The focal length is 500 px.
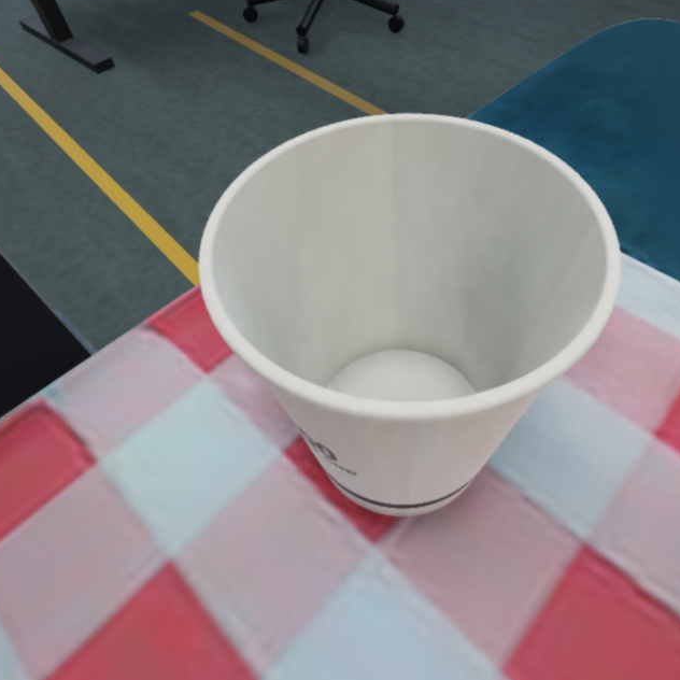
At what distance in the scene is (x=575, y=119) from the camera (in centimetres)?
24.4

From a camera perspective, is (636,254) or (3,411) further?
(3,411)

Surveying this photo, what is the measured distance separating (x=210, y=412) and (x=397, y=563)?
0.247 feet

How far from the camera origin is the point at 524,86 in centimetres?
26.5

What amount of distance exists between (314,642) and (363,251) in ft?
0.330

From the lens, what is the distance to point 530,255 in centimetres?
11.1

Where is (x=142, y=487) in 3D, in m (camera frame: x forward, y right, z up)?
(0.157, -0.059, -0.044)

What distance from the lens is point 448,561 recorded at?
138 mm

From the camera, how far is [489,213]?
0.116 m

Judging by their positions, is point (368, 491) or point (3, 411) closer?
point (368, 491)

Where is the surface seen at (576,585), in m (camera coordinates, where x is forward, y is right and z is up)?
(0.131, 0.061, -0.064)

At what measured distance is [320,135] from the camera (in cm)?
10.7

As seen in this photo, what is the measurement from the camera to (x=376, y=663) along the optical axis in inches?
4.98

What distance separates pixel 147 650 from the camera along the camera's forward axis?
13.3cm

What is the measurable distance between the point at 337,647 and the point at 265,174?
0.114 metres

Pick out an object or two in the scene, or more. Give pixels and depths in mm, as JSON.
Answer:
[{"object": "white paper cup", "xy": [465, 241], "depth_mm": 126}]

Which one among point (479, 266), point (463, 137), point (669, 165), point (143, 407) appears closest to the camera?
point (463, 137)

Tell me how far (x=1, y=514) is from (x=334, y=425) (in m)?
0.128
